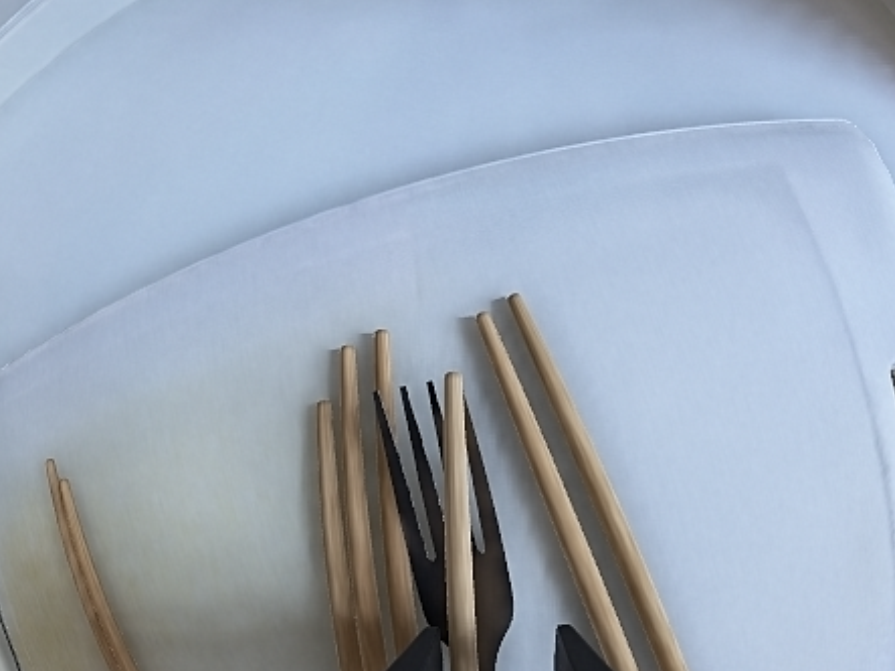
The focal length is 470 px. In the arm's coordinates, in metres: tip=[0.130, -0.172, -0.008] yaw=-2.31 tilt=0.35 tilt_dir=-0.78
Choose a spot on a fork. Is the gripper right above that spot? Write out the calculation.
Fork: pixel (495, 597)
Going straight down, the gripper lands at: (497, 629)
Error right in the image: about 0.000 m
Error up in the image: about 0.008 m
Image right, in the arm's axes = (cos(yaw), sin(yaw)) = (cos(-2.31), sin(-2.31)) = (-0.674, -0.739)
Image up, in the arm's axes = (-sin(yaw), cos(yaw)) = (0.739, -0.674)
Move = error right * image right + error up * image up = 0.000 * (-0.674, -0.739) + 0.008 * (0.739, -0.674) = (0.006, -0.005) m
Target = tip + move = (0.130, -0.172) + (0.006, -0.005) = (0.136, -0.177) m
Length of the move = sqrt(0.006^2 + (-0.005)^2) = 0.008 m
Lined up (within 0.02 m)? 0.008 < 0.02, so yes
